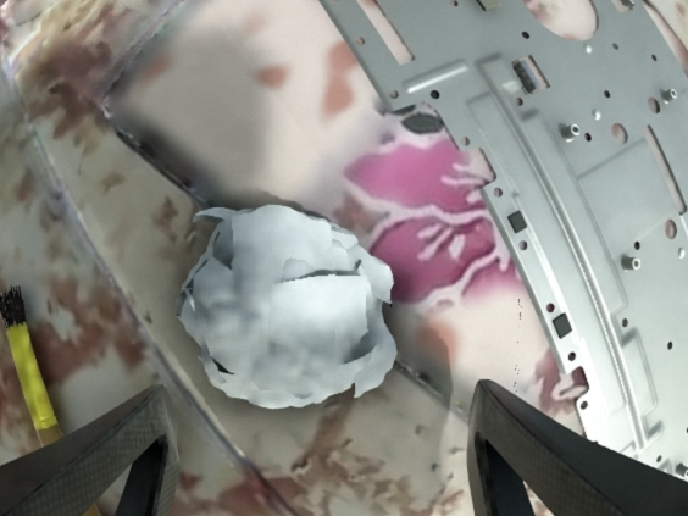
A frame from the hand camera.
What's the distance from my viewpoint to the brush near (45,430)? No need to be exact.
Roughly 4 in
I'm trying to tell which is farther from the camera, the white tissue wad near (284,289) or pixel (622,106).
Pixel (622,106)
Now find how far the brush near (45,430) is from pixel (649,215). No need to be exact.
Roughly 8 in
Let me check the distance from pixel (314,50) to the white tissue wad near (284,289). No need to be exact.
Roughly 3 in
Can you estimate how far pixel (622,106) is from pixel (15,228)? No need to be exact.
Roughly 8 in
